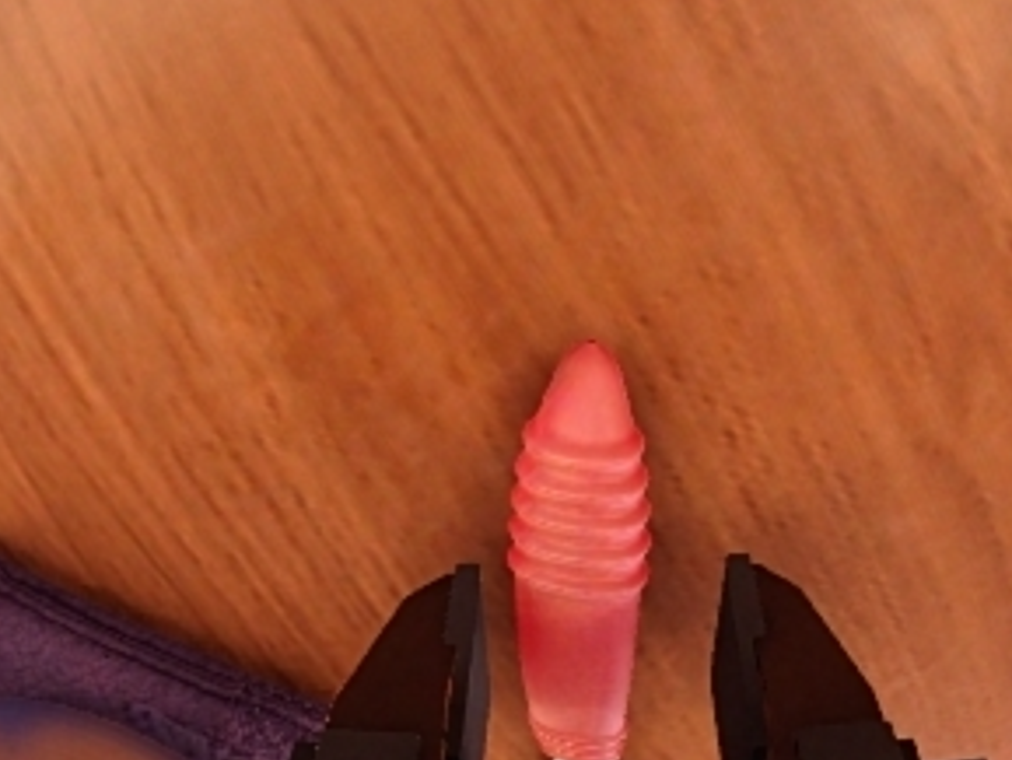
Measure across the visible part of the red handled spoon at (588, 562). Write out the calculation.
Physical size ≈ 2.0 cm
Endpoints: (508, 562), (647, 562)
Size in pixels = 647 − 508 = 139 px
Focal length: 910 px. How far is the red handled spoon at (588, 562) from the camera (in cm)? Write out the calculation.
Distance from the camera = focal length × physical size ÷ size in pixels = 910 × 2.0 ÷ 139 = 13.1 cm
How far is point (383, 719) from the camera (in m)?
0.104
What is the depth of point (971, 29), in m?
0.109
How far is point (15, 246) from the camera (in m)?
0.122
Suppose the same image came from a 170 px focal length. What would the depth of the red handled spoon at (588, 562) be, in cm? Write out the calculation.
Distance from the camera = focal length × physical size ÷ size in pixels = 170 × 2.0 ÷ 139 = 2.4 cm
